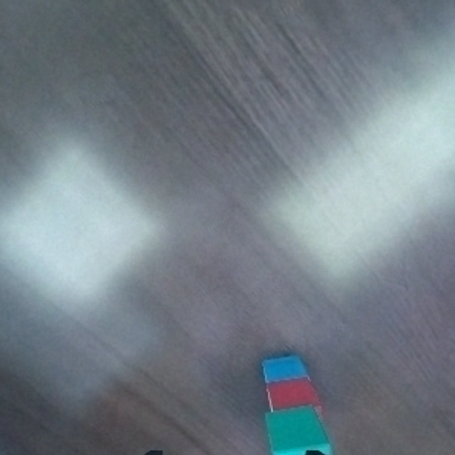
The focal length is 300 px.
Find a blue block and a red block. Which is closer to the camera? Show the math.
Blue block: at (282, 365), depth ≈ 22.3 cm
Red block: at (291, 399), depth ≈ 18.8 cm
Depths: 18.8 < 22.3
Closer: red block
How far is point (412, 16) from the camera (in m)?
0.17
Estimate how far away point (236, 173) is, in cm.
19.1
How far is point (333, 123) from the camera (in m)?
0.18
